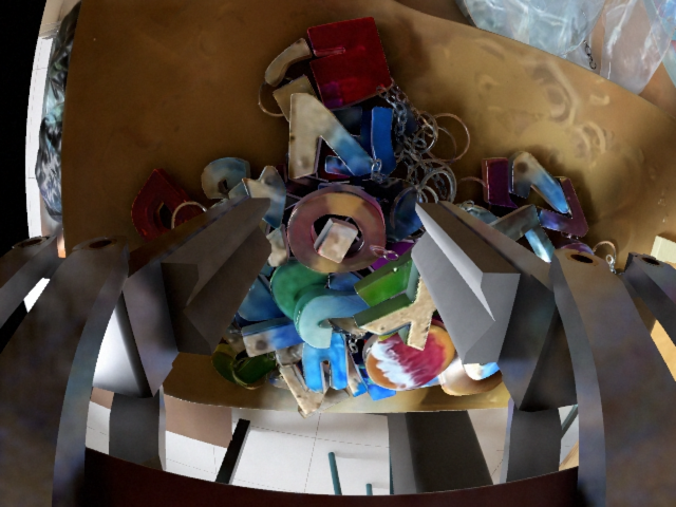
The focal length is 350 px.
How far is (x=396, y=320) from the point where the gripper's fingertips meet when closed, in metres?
0.054

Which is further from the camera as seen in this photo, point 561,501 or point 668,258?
point 668,258

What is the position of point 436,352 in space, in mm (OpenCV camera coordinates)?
(55, 55, 183)

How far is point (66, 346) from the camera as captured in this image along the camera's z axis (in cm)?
2.2

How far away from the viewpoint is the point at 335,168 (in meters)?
0.152

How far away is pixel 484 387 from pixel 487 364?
27mm

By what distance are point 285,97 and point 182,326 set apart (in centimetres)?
12.7

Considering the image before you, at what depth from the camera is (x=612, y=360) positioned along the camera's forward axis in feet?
0.070

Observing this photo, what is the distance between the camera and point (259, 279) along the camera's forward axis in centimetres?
16.6

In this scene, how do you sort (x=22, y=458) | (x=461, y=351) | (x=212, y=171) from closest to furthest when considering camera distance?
(x=22, y=458)
(x=461, y=351)
(x=212, y=171)

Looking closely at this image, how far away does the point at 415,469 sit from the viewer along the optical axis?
0.544m

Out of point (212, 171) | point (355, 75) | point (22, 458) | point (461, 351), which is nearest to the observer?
point (22, 458)

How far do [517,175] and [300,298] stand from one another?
0.419ft

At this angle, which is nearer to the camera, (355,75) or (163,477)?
(163,477)

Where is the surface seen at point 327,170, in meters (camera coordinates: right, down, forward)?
(-0.004, -0.037, 0.152)

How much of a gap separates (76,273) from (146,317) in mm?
18

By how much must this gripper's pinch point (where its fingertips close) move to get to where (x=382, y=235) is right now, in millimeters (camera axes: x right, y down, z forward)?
(18, 2, 27)

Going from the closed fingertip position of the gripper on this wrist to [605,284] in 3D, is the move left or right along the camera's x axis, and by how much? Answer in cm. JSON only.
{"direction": "right", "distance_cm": 3.3}

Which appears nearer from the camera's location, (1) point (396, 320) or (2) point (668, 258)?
(1) point (396, 320)

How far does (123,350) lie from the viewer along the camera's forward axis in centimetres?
4.7

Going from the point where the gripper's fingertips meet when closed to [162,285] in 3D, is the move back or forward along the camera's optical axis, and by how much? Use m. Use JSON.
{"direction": "back", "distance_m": 0.063}

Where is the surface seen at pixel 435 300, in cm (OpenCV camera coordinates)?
(2.5, 1.2, 8.4)

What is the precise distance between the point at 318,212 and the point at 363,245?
0.97 inches

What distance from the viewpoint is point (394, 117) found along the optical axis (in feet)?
0.486

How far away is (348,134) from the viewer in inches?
5.68

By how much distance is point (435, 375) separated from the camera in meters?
0.192

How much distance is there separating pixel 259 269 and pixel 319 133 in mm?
74
